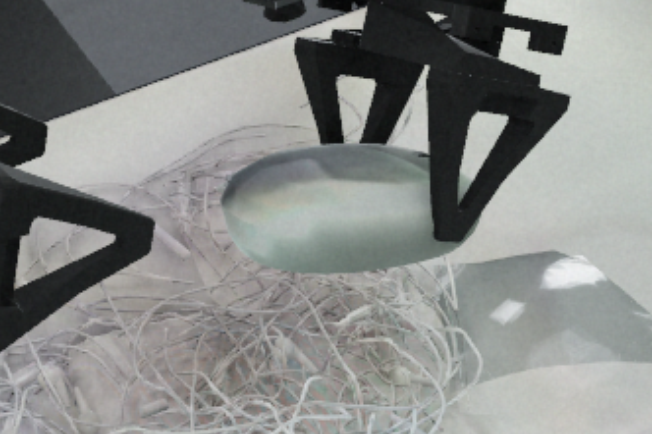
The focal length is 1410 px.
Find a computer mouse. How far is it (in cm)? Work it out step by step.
Pixel: (293, 224)
Edge pixels: (224, 216), (430, 202)
Apparent span = √((430 - 224)² + (216 - 202)²) = 206 px
Real span ≈ 8.9 cm
Depth = focal length × real span / apparent span = 1410 × 8.9 / 206 = 60.9 cm
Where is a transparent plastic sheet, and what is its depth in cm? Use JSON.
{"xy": [564, 291], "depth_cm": 75.1}
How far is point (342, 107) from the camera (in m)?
0.89
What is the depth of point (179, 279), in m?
0.77
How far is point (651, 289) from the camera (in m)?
0.80
